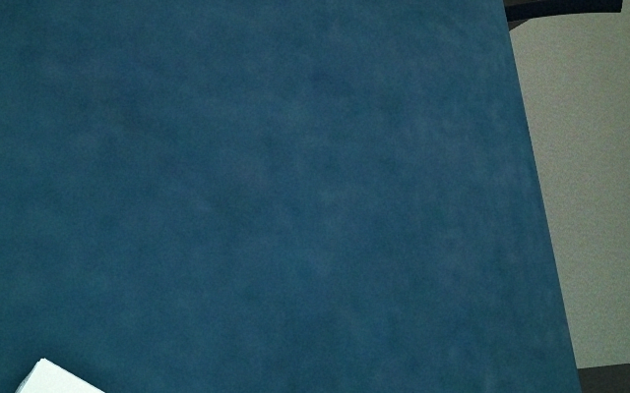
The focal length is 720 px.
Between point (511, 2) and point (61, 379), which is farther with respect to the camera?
point (511, 2)

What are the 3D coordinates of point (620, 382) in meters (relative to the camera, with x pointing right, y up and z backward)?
(0.207, -0.126, -0.486)

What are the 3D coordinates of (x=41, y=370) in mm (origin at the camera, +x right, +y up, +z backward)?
(-84, -54, -222)

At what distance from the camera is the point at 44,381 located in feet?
0.726

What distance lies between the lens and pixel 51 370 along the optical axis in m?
0.223

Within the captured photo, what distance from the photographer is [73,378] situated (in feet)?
0.743

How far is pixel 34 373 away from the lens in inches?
8.68

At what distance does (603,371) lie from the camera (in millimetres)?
497

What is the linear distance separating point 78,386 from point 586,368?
39.2 centimetres

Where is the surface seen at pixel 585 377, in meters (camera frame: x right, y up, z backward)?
(0.191, -0.128, -0.508)

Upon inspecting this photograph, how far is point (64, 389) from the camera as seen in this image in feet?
0.735

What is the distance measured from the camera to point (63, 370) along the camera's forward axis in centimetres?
22.6

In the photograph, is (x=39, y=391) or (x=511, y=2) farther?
(x=511, y=2)

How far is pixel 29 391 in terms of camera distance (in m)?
0.218

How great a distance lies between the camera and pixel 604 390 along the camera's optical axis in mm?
495

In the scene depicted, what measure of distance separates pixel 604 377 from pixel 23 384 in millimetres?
405

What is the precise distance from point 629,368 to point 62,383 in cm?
39.2
